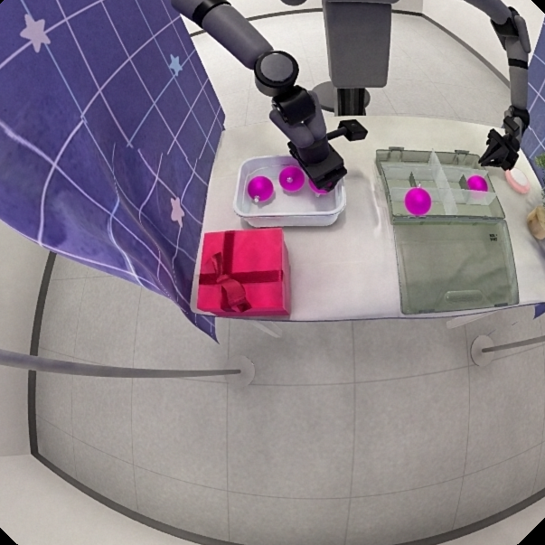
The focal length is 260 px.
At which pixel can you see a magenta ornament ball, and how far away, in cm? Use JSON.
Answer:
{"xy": [419, 201], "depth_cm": 42.8}

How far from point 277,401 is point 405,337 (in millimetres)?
672

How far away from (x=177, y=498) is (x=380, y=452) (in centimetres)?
109.6

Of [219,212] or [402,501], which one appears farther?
[402,501]

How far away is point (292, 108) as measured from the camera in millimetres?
325

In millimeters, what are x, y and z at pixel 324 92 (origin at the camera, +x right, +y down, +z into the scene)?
(280, -938, 1104)

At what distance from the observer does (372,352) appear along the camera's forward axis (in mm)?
1095

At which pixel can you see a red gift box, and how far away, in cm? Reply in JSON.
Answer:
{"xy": [252, 275], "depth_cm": 41.7}

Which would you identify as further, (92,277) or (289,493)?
(92,277)

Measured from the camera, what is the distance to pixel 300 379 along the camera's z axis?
1119mm

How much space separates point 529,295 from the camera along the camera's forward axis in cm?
37.5

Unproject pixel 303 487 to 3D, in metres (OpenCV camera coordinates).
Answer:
(0.151, 1.020, 0.921)

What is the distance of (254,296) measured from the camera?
1.326 feet

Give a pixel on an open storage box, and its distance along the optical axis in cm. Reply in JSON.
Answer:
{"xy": [446, 242], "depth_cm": 44.1}

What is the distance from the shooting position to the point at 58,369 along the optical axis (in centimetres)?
28.1

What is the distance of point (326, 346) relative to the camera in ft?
3.769

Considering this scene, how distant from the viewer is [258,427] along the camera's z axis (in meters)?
1.070

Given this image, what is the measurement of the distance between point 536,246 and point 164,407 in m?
1.659

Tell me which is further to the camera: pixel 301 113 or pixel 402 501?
pixel 402 501

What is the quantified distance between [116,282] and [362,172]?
1.611m

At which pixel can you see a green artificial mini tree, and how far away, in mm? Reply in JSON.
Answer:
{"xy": [542, 216], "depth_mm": 377}
